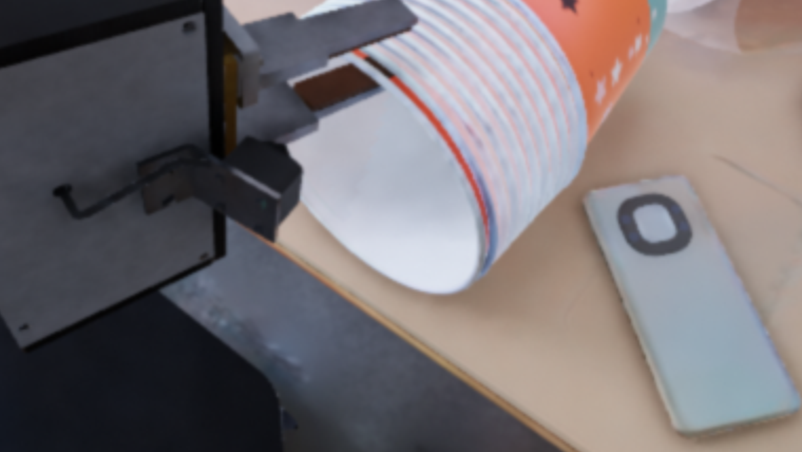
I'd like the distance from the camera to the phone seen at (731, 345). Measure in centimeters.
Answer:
~39.4 cm.
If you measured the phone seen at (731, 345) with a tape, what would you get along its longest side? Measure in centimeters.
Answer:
~16.0 cm.
